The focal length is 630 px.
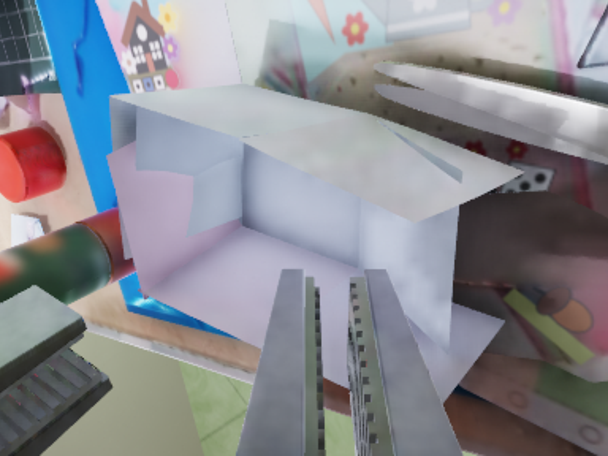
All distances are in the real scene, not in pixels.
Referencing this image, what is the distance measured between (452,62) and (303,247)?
0.077 metres

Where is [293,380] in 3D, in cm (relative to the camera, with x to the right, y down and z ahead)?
(-0.2, 2.4, 9.8)

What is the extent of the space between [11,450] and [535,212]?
0.145 meters

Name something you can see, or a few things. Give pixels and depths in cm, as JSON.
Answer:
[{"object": "red glue cap", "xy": [18, 157], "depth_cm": 28.4}]

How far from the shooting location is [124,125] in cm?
17.0

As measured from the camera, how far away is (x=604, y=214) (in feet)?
0.482

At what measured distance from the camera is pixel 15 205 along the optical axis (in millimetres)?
346

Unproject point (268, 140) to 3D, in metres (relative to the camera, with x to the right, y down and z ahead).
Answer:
(-0.008, -0.020, 0.141)

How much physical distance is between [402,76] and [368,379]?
0.283 feet

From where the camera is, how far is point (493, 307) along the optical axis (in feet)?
0.568

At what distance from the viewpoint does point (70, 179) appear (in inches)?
11.95

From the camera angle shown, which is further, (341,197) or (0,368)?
(341,197)

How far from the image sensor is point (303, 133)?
14.9cm

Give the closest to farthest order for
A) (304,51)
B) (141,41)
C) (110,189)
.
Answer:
1. (304,51)
2. (141,41)
3. (110,189)

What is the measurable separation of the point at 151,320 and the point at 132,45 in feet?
0.440

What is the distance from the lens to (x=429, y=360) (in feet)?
0.509

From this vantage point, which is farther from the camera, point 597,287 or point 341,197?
point 341,197

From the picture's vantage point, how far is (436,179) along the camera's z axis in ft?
0.444
